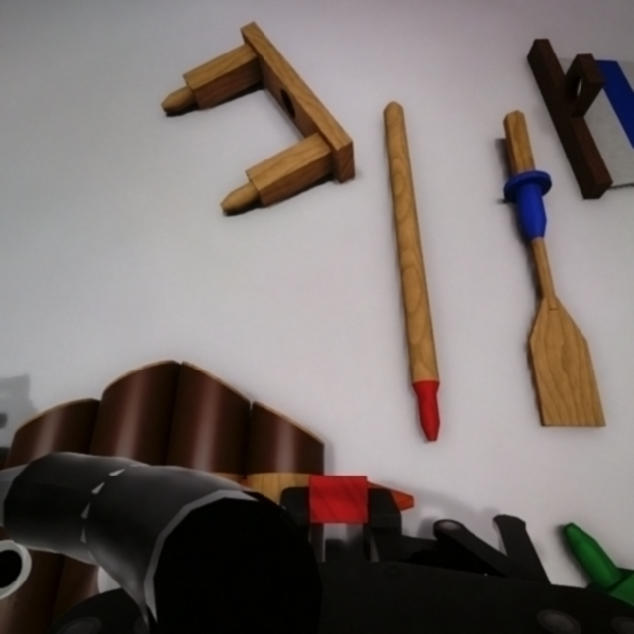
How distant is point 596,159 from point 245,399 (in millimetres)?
226

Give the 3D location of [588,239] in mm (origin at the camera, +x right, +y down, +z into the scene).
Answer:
(145, -41, 229)

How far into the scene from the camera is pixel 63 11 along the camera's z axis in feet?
1.054

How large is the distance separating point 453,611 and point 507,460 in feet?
0.424

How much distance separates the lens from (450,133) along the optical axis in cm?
26.3

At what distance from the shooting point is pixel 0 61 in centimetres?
29.6

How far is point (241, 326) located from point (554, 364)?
14.5 centimetres

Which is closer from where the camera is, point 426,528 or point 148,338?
point 426,528

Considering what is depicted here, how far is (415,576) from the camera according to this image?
0.249ft

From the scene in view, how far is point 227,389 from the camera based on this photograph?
16.6 cm

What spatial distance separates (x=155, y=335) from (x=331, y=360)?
8.6 centimetres

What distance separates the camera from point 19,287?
0.717 feet

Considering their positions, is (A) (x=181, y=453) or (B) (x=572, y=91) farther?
(B) (x=572, y=91)

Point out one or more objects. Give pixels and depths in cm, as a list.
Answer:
- wooden bracket [314,153]: 22.8 cm
- mast [402,183]: 23.0 cm
- oar [575,376]: 19.0 cm

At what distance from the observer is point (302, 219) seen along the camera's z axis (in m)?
0.236

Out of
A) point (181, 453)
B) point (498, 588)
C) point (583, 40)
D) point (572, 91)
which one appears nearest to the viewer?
point (498, 588)

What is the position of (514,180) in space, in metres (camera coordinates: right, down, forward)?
(0.102, -0.071, 0.222)

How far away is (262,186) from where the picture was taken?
224mm
